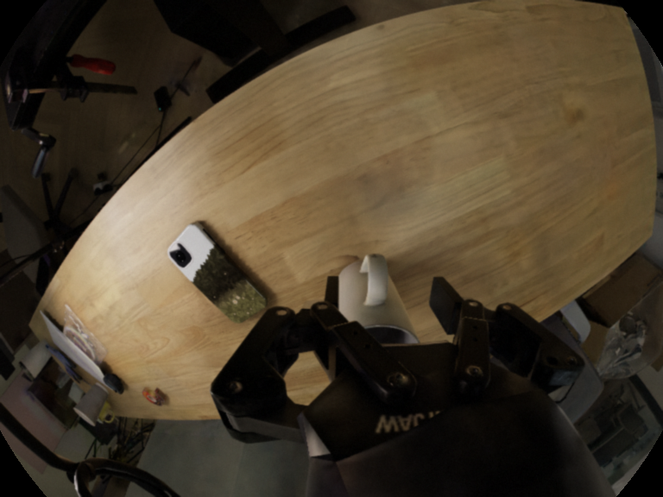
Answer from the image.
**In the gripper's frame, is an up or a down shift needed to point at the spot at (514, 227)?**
Up

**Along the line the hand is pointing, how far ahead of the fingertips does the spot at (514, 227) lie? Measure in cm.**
13.7 cm

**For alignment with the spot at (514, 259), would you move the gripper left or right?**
Right

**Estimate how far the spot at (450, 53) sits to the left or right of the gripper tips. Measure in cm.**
Right: 9.0 cm

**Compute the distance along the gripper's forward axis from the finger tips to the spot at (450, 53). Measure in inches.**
4.3 in

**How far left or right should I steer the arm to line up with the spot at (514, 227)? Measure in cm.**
Right: 20.5 cm

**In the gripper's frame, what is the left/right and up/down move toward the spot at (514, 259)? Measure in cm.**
Right: 22.0 cm and down: 3.1 cm

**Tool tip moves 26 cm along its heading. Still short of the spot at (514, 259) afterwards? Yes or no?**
No

